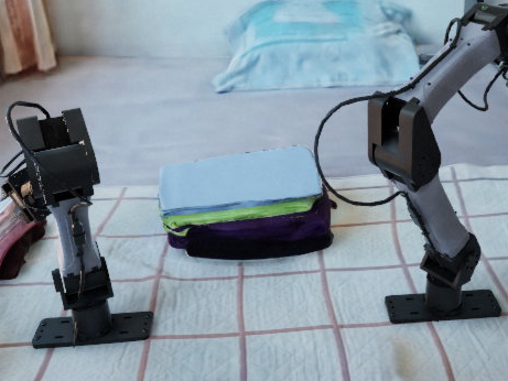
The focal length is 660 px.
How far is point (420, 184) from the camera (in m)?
0.960
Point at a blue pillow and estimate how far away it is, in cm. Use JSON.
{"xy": [319, 28], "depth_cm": 240.2}
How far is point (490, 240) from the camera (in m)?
1.397
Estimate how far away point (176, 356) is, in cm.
109.9
